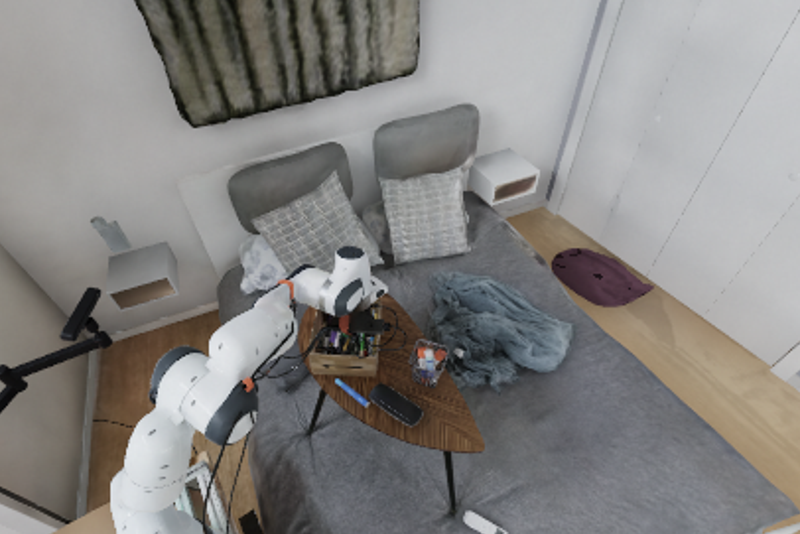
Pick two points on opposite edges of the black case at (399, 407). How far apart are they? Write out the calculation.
True size ~ 15.6 cm
Edges: (372, 389), (419, 420)
Size in the image = sqrt((419 - 372)**2 + (420 - 389)**2) = 56 px
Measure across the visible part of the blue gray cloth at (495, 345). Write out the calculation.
True size ~ 58.0 cm
Edges: (425, 304), (542, 372)
Size in the image = sqrt((542 - 425)**2 + (372 - 304)**2) = 135 px
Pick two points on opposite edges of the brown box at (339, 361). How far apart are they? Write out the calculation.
True size ~ 20.3 cm
Edges: (309, 361), (377, 361)
Size in the image = 377 - 309 = 68 px
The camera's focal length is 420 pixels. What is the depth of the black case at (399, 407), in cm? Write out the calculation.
Distance from the camera = focal length * true size / size in the image = 420 * 15.6 / 56 = 117.0 cm
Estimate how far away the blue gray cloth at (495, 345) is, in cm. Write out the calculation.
Distance from the camera = focal length * true size / size in the image = 420 * 58.0 / 135 = 180.4 cm
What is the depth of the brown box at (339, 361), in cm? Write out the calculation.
Distance from the camera = focal length * true size / size in the image = 420 * 20.3 / 68 = 125.4 cm
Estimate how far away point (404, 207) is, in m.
2.187
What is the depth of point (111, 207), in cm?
212.9
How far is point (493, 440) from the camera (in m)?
1.574
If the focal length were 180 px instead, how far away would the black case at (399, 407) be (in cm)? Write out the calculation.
Distance from the camera = focal length * true size / size in the image = 180 * 15.6 / 56 = 50.1 cm
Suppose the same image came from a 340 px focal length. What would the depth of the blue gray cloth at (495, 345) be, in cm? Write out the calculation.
Distance from the camera = focal length * true size / size in the image = 340 * 58.0 / 135 = 146.1 cm
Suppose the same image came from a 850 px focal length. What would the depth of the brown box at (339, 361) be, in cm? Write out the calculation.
Distance from the camera = focal length * true size / size in the image = 850 * 20.3 / 68 = 253.8 cm
